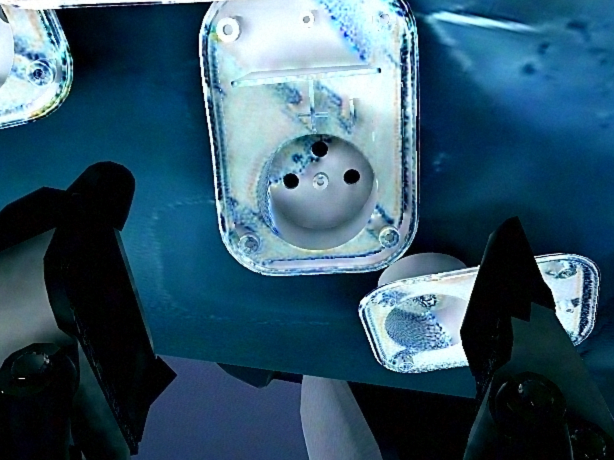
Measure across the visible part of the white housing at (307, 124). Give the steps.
Real size ~ 5.7 cm
Endpoints: (209, 129), (419, 119)
Size in pixels = sqrt((419 - 209)**2 + (129 - 119)**2) = 210 px
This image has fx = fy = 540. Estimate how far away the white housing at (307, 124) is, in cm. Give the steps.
Distance from the camera = focal length * real size / size in pixels = 540 * 5.7 / 210 = 14.7 cm
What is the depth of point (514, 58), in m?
0.152
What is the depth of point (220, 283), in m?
0.216
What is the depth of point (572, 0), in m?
0.141
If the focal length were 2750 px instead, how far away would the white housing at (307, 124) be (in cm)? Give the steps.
Distance from the camera = focal length * real size / size in pixels = 2750 * 5.7 / 210 = 74.6 cm
